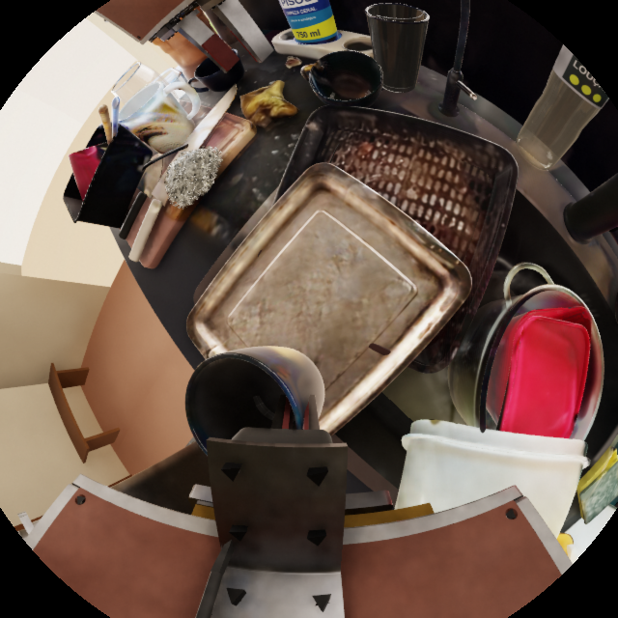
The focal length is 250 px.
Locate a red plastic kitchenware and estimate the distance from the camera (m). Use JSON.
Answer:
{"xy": [527, 408], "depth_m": 0.178}

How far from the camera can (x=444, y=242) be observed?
0.714ft

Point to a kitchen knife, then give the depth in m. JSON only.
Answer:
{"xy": [202, 135], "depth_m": 0.288}

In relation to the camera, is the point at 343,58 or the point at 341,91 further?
the point at 341,91

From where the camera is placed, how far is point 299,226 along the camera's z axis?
264mm

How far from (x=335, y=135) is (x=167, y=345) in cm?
173.0

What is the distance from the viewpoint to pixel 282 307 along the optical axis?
26.3 centimetres

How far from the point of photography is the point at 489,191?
19.1 centimetres

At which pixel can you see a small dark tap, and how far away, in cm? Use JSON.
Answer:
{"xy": [453, 95], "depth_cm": 18.6}

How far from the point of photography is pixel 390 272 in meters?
0.234

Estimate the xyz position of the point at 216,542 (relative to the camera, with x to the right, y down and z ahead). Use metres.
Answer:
(-0.024, 0.060, 0.042)

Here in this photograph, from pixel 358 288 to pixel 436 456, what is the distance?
0.180m

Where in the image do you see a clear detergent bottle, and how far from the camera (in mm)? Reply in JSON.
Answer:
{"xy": [533, 138], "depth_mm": 156}

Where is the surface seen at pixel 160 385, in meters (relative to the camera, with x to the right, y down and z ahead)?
(-1.089, 0.564, 1.582)

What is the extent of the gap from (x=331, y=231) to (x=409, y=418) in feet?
0.986

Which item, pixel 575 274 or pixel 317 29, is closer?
pixel 575 274

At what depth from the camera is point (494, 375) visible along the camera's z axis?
0.239 m

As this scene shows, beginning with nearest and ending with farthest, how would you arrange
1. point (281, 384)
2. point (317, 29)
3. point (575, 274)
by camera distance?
point (281, 384), point (575, 274), point (317, 29)

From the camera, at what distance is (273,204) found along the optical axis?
261 mm

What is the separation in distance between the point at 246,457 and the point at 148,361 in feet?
6.650

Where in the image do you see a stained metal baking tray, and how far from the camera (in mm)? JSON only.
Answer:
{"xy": [346, 241], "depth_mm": 247}

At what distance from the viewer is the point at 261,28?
1.028 feet
